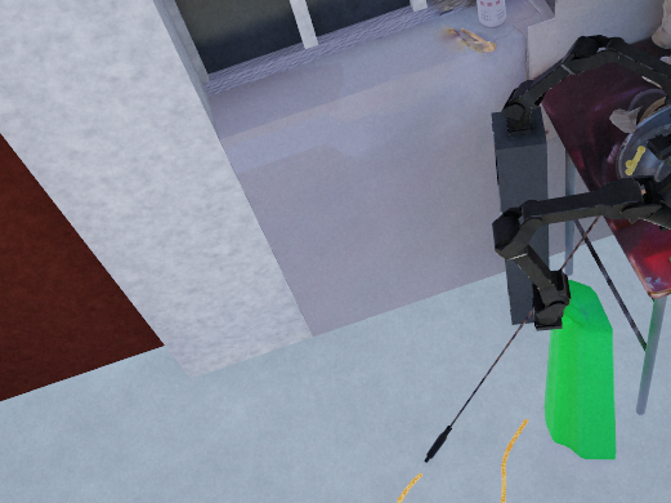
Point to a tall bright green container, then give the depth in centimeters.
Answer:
[567, 421], 280.5 centimeters

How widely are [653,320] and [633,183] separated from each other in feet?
2.830

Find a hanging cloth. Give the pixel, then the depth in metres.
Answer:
[667, 35], 2.423 metres

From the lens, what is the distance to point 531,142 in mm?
2424

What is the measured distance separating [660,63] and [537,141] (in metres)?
0.459

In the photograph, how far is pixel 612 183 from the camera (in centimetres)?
171.7

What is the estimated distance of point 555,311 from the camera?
6.556ft

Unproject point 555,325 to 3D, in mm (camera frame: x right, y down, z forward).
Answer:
(521, 175, 2070)

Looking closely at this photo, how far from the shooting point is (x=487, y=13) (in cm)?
244.7

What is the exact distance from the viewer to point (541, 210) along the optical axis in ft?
5.714

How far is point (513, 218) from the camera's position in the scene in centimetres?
181.9

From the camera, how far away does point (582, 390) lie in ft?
8.466

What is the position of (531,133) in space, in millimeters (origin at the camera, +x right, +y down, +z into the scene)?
(547, -329, 2442)

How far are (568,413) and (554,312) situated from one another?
87.5 cm

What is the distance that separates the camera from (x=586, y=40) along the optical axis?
209.9cm

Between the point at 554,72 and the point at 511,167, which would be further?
the point at 511,167

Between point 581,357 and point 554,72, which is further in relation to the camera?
point 581,357

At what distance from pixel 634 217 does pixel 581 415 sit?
45.74 inches

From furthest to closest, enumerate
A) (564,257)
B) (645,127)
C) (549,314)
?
(564,257) > (645,127) > (549,314)

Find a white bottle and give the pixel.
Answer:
(486, 7)
